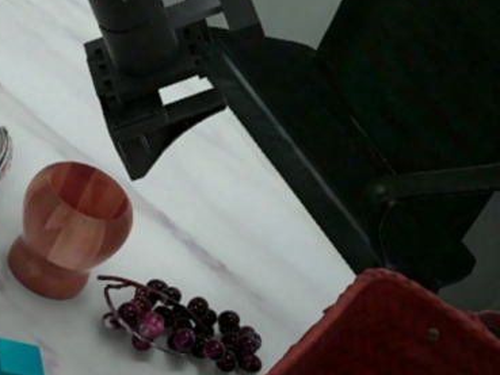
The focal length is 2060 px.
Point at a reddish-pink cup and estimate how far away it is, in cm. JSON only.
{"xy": [52, 243], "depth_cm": 175.5}
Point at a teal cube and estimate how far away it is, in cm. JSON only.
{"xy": [12, 368], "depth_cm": 164.1}
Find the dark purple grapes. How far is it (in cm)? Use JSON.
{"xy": [228, 351], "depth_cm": 181.3}
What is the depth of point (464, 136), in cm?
261.2
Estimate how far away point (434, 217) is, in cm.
267.8
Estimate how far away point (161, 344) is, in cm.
181.3
